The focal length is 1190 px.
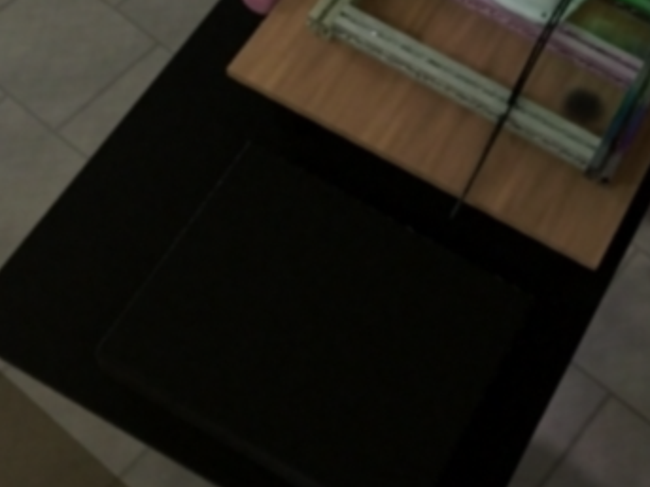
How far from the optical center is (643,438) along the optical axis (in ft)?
7.658

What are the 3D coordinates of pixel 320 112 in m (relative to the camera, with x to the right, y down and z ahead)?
(-0.006, -0.193, 1.750)

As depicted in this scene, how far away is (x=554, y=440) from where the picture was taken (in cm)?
232.5

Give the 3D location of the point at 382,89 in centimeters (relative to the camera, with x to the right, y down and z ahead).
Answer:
(8.6, -23.0, 177.1)

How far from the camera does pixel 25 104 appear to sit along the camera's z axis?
2.557 m

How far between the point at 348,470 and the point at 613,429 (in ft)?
3.049

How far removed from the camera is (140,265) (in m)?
1.779

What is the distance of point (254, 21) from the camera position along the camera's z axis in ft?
6.424

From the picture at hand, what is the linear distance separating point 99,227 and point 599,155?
743 mm

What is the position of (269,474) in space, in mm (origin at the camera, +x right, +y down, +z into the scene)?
(-73, 314, 1667)

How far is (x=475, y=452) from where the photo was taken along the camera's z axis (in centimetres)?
169.2

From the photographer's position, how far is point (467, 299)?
5.531ft

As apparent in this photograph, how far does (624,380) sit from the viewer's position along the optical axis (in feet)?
7.805

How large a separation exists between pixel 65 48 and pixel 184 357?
1197mm

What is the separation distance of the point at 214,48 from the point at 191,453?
25.79 inches

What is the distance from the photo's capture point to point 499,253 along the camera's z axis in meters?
1.815

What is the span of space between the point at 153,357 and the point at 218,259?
162 mm
